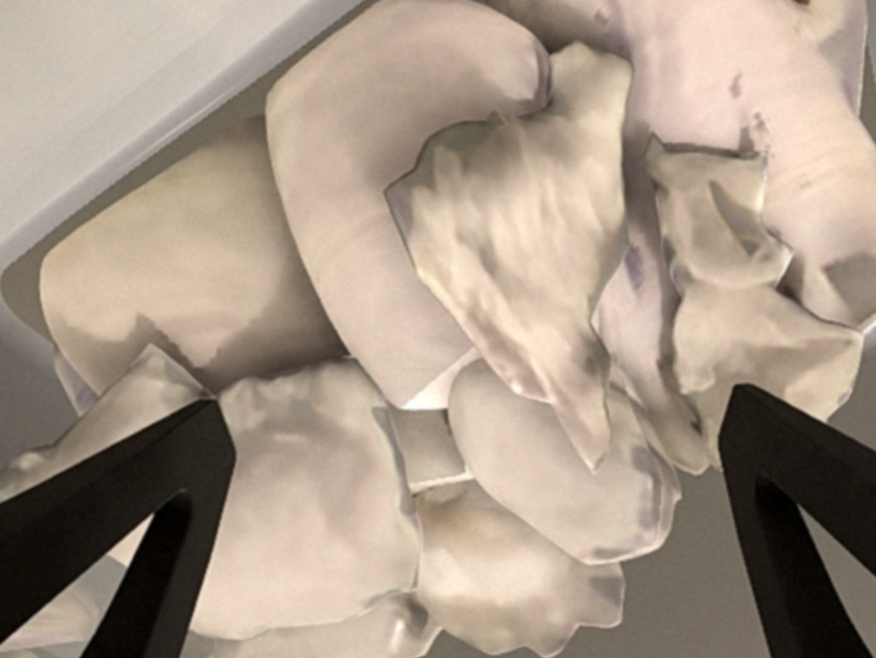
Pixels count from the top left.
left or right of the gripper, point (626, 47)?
Right.
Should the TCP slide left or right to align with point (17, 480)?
Left.
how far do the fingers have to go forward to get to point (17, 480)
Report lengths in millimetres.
19 mm.
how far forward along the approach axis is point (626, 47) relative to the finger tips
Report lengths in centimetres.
9.5 cm.
